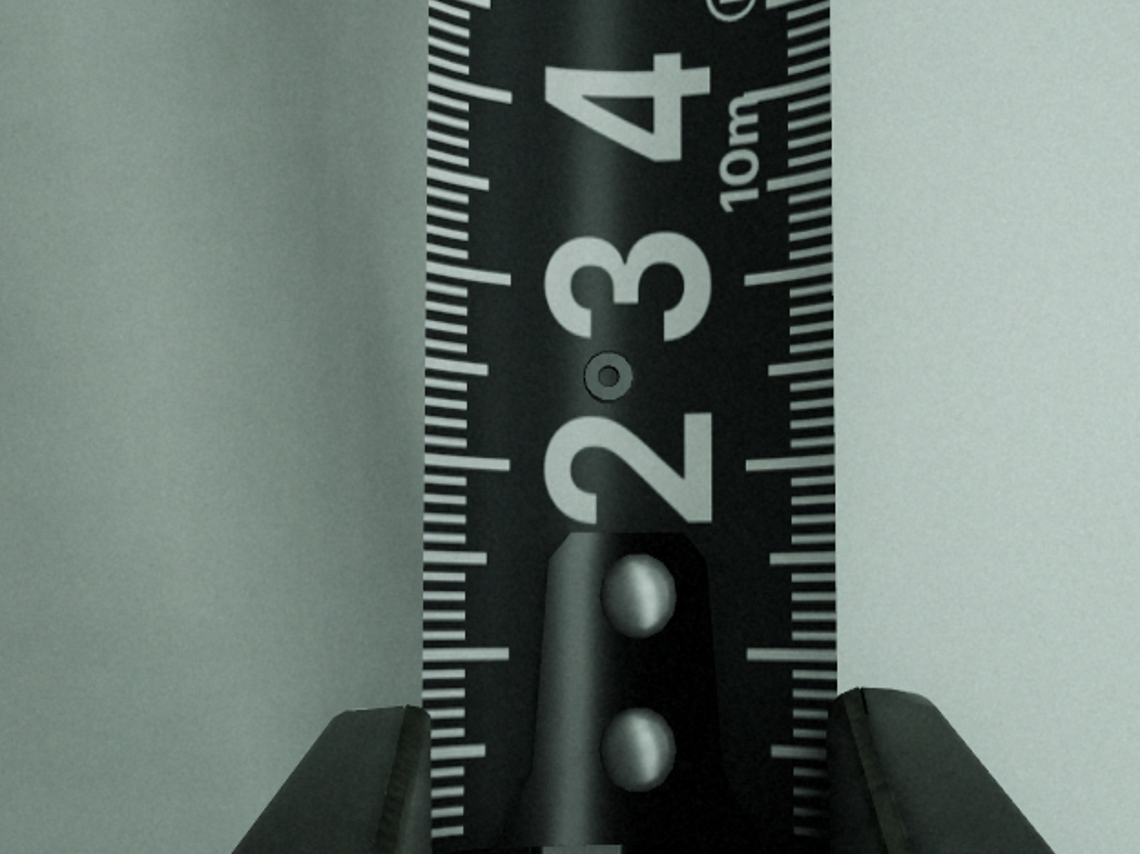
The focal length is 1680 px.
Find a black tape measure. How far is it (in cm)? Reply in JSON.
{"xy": [686, 652], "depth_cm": 8.9}
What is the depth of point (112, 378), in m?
0.163
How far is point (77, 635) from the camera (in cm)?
16.1
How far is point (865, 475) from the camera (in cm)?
15.7
